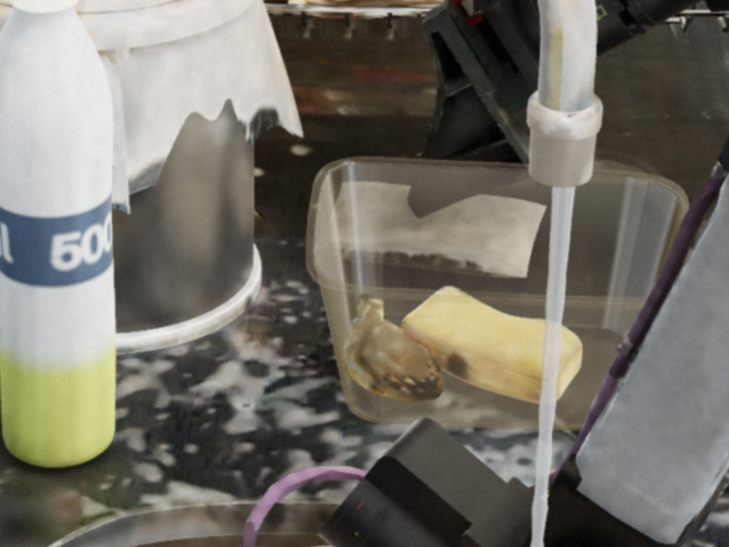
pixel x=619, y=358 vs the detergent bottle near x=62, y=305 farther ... The detergent bottle near x=62, y=305
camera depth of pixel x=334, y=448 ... 4.2 feet
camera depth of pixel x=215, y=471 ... 4.2 feet
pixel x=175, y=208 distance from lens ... 4.4 feet
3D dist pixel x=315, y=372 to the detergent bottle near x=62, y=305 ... 0.6 feet
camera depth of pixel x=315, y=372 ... 4.4 feet
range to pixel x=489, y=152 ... 4.6 feet
